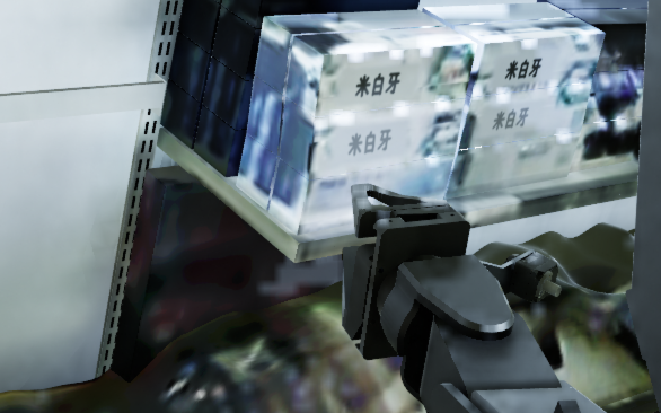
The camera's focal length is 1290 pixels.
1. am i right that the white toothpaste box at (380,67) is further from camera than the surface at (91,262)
no
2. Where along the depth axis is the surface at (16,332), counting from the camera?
1.54 m
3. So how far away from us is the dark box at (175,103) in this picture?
1.49 m
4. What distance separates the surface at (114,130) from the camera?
1.49 m
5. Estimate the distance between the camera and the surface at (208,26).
1.42 m
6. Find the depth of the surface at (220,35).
1.40 m
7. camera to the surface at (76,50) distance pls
1.40 m
